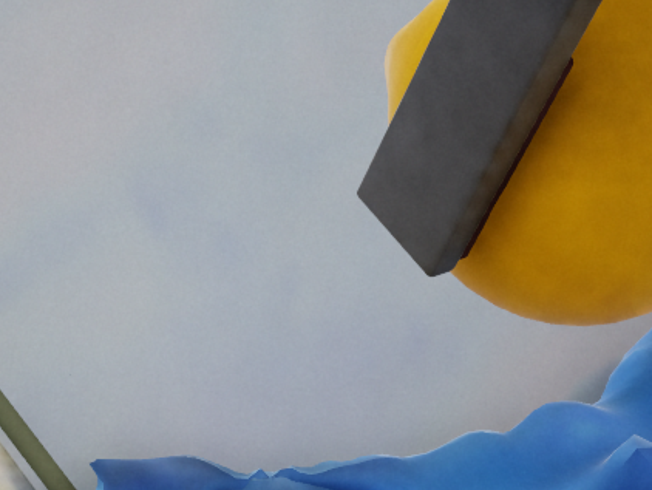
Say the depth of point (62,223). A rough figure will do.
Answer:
Around 70 cm
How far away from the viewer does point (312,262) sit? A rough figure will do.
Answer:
Around 75 cm
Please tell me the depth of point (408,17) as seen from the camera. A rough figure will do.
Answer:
Around 79 cm
